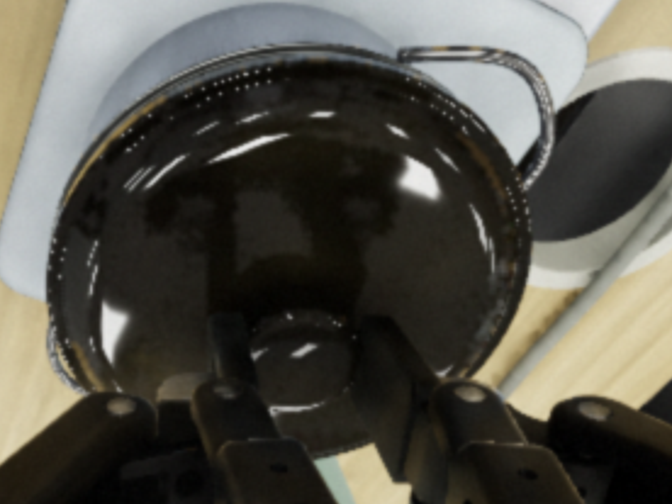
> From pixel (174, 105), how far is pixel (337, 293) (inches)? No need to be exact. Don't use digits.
two inches
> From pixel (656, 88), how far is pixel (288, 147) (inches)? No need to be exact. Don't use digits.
thirty-nine inches
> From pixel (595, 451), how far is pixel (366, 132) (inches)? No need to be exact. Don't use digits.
three inches
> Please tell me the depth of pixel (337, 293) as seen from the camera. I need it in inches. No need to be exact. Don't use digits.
seven inches
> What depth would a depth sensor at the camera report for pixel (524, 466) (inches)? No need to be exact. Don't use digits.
four inches
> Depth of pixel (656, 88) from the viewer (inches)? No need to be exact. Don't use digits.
forty-two inches
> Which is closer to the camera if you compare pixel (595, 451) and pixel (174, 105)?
pixel (595, 451)
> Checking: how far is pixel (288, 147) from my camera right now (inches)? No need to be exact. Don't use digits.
six inches
